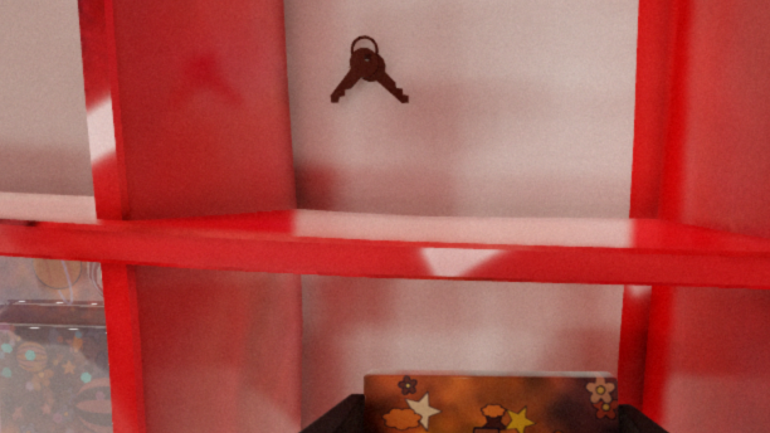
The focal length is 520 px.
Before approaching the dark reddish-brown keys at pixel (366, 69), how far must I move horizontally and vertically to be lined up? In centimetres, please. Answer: 4.0 centimetres to the left, 6.6 centimetres up
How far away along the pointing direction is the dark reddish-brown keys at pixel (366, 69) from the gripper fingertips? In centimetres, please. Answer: About 8.3 centimetres
